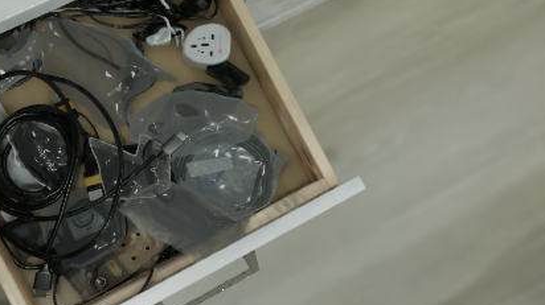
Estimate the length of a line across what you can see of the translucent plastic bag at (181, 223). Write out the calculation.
Physical span ≈ 7.3 cm
Edge pixels: (173, 247), (193, 190)
Apparent span = √((193 − 173)² + (247 − 190)²) = 60 px
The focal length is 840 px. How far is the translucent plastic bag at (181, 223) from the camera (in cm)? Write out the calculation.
Distance from the camera = focal length × physical span / apparent span = 840 × 7.3 / 60 = 102.2 cm
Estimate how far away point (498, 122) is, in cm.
203.2
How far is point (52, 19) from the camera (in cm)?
104.5
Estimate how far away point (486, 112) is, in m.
2.028
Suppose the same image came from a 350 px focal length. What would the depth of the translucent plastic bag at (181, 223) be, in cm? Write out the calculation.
Distance from the camera = focal length × physical span / apparent span = 350 × 7.3 / 60 = 42.6 cm
